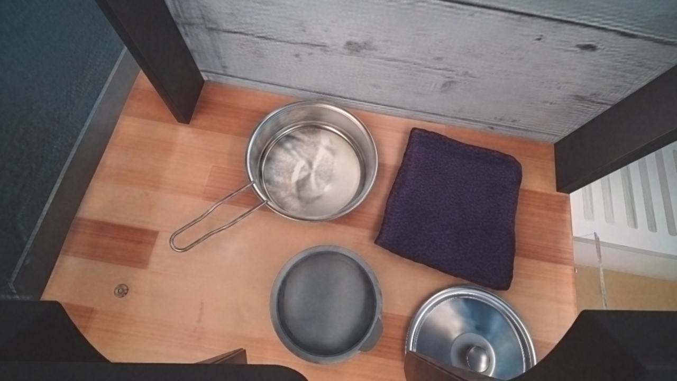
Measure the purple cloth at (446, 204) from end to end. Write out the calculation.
Real size ≈ 10.0 cm
Opposite edges: (392, 187), (515, 226)
Size in the image = sqrt((515 - 392)^2 + (226 - 187)^2) = 129 px
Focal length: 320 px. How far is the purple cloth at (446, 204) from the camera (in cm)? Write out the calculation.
Distance from the camera = focal length * real size / size in the image = 320 * 10.0 / 129 = 24.8 cm
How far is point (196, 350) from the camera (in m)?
0.219
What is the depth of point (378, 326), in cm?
18.2
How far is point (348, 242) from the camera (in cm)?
25.0
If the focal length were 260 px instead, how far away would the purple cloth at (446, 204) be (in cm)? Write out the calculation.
Distance from the camera = focal length * real size / size in the image = 260 * 10.0 / 129 = 20.2 cm
